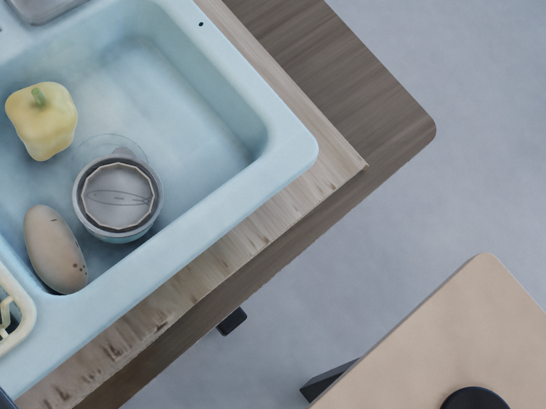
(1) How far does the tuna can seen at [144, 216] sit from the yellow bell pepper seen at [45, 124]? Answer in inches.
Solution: 3.8 inches
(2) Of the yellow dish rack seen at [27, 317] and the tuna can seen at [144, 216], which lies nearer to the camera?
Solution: the yellow dish rack
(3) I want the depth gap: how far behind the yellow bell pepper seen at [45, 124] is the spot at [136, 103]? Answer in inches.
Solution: 3.3 inches
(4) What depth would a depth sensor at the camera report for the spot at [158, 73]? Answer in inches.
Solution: 23.8 inches
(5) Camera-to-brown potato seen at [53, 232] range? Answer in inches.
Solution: 20.1 inches
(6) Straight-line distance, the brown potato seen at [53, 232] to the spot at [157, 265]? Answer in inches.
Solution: 3.2 inches
